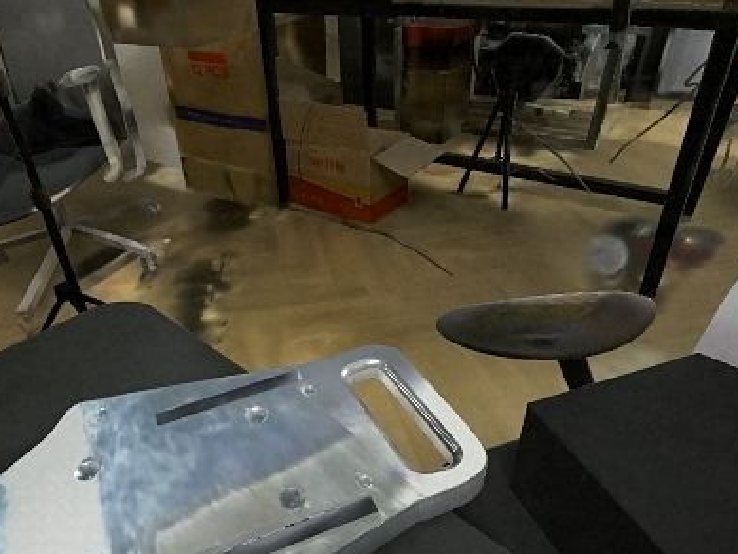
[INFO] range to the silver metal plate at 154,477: 29.5 centimetres
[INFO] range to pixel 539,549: 56.2 centimetres
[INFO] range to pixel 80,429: 32.4 centimetres
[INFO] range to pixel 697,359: 61.7 centimetres
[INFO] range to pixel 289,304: 177.7 centimetres
